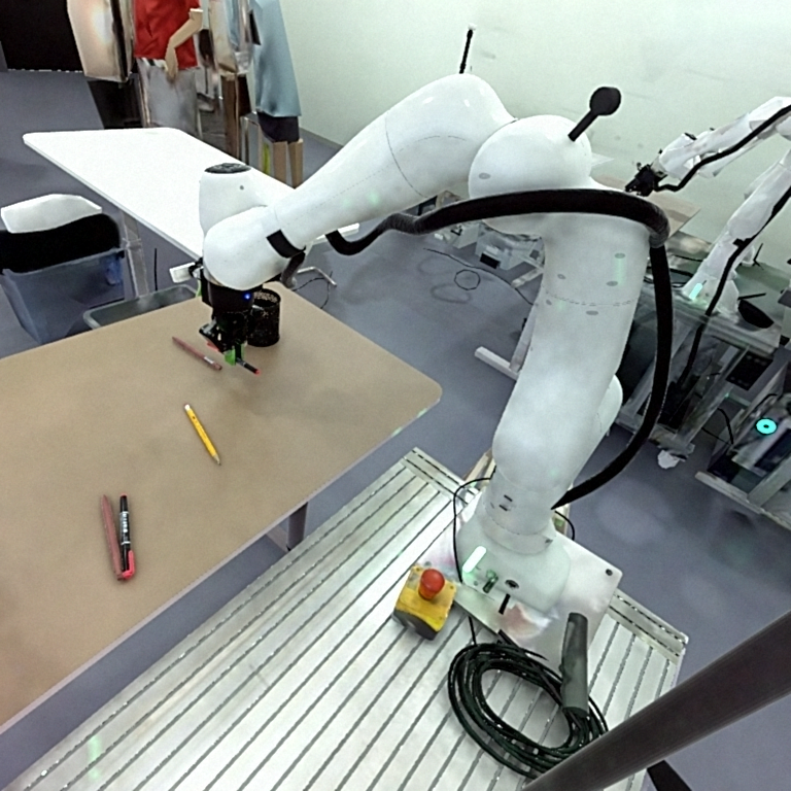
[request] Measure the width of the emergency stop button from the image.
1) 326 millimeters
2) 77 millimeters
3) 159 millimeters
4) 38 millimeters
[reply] 2)
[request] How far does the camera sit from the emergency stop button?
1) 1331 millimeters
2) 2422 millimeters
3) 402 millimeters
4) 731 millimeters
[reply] 4)
